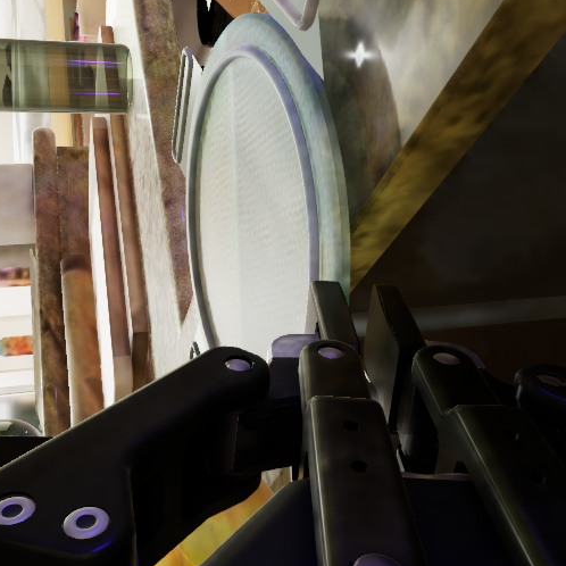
Less than 8.9 centimeters from the camera: is that where point (268, 304) is? Reply YES or NO.
NO.
Tell me how far into the scene the clear bottle at (11, 88) sits, measured from the camera.
58.0 centimeters.
Which one is less deep in the scene, the thin brown slab at (116, 358) or point (43, 211)?
The thin brown slab at (116, 358).
Between point (359, 63) and point (433, 280), which is nearer the lens?
Point (359, 63).
Length of the straight line joining the clear bottle at (11, 88) and the thin brown slab at (116, 358)?
27.3 centimeters.
What's the distance to point (242, 563) from the camera position?
7.8 centimeters.
